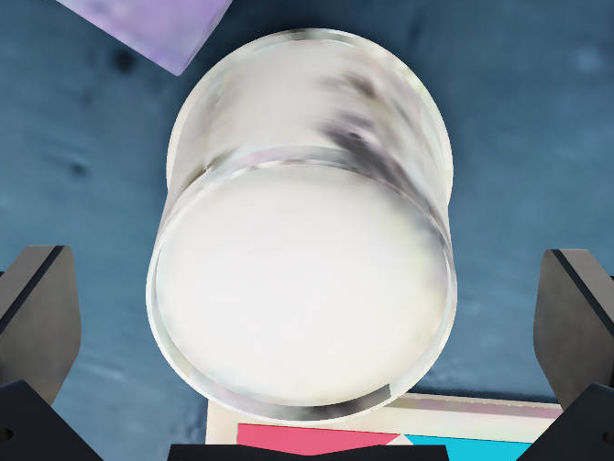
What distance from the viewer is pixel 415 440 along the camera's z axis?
248 mm

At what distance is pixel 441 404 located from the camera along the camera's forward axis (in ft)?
0.812

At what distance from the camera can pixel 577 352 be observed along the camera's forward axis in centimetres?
12.7

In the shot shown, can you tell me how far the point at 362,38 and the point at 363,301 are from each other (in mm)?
83

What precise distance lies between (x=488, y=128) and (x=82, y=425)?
154 mm

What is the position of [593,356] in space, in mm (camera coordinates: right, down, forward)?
(43, 19, 120)

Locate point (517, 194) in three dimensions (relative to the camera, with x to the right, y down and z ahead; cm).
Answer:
(5.9, -1.0, 22.8)

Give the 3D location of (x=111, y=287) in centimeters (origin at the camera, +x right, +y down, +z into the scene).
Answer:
(-5.7, 1.7, 23.8)

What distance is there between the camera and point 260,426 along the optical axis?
0.807 ft

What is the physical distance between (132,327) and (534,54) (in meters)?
0.139

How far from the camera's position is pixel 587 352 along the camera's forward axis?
123mm

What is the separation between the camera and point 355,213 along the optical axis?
0.494 ft

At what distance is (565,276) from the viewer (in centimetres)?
13.4

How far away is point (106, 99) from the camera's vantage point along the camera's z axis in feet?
0.715

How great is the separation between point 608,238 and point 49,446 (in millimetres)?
191

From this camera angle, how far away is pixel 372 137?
15.9cm
